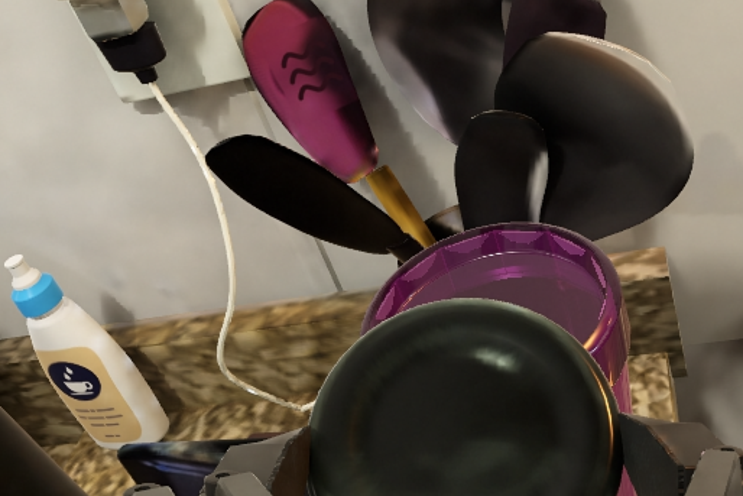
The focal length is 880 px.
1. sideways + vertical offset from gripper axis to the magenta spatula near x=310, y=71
left 6.7 cm, then up 11.3 cm
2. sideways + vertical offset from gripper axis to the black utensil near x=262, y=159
left 6.9 cm, then up 6.9 cm
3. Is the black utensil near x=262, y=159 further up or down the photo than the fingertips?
up
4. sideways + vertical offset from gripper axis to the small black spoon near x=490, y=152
right 1.7 cm, then up 7.2 cm
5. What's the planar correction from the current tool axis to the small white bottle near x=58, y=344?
left 23.0 cm, then down 4.4 cm
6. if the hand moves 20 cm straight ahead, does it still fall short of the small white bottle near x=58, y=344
yes
